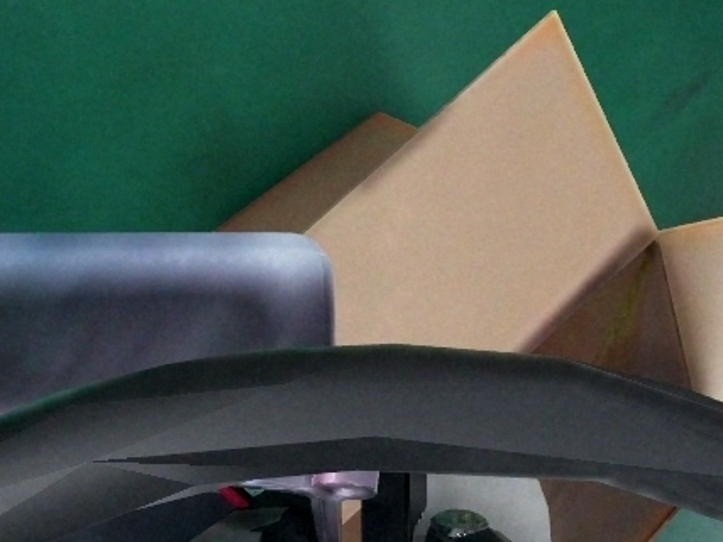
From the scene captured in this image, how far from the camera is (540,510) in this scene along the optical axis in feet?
0.521

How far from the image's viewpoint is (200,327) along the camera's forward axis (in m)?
0.155

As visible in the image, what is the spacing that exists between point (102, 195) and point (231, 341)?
0.236 meters

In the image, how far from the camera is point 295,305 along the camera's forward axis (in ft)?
0.515

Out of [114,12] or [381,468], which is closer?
[381,468]

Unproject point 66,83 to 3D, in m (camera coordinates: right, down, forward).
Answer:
(-0.094, -0.060, 0.354)

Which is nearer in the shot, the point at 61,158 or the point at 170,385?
the point at 170,385

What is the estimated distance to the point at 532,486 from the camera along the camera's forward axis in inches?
6.28

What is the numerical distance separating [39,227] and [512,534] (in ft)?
0.823

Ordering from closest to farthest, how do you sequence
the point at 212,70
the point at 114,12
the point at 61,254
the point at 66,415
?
the point at 66,415, the point at 61,254, the point at 114,12, the point at 212,70

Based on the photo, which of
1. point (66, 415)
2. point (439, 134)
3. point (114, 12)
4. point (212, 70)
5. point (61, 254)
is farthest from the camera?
point (212, 70)

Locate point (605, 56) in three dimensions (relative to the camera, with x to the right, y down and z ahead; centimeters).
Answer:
(10.8, -9.5, 49.5)

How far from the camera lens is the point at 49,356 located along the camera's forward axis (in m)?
0.153

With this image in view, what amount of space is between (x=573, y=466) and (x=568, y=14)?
0.439 meters

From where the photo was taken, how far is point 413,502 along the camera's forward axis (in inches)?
6.25

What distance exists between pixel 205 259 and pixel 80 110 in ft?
0.713

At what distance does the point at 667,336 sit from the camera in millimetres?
346

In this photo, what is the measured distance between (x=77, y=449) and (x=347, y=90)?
382 millimetres

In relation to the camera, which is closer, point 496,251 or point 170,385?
point 170,385

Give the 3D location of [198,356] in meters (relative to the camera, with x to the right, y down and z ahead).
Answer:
(-0.022, 0.012, 0.153)

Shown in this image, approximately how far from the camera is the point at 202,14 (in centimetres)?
37.2

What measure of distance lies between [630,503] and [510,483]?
0.806ft

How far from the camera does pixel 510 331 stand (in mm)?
309
